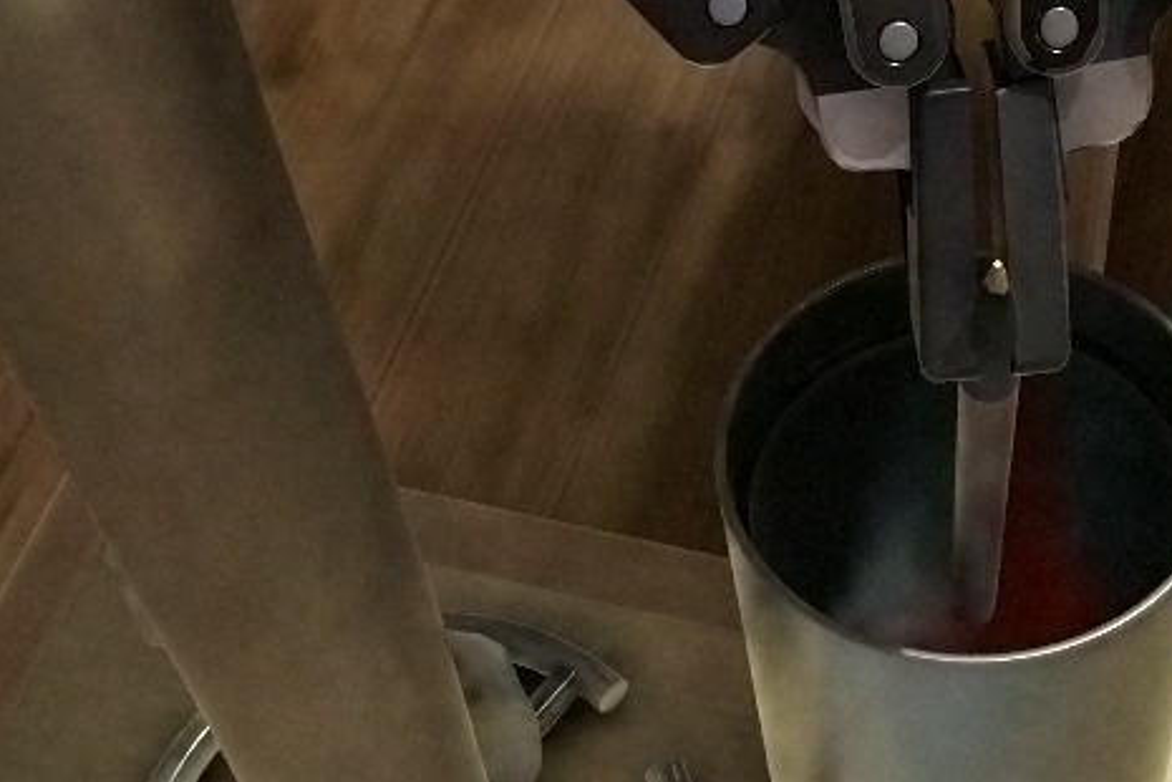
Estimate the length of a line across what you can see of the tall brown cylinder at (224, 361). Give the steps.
Physical size: about 4.8 cm
Edge pixels: (55, 448), (334, 305)
Size in the image = sqrt((334 - 55)^2 + (448 - 305)^2) = 314 px
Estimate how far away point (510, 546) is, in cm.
58.3
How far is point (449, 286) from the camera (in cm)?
162.9
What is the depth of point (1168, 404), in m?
0.378
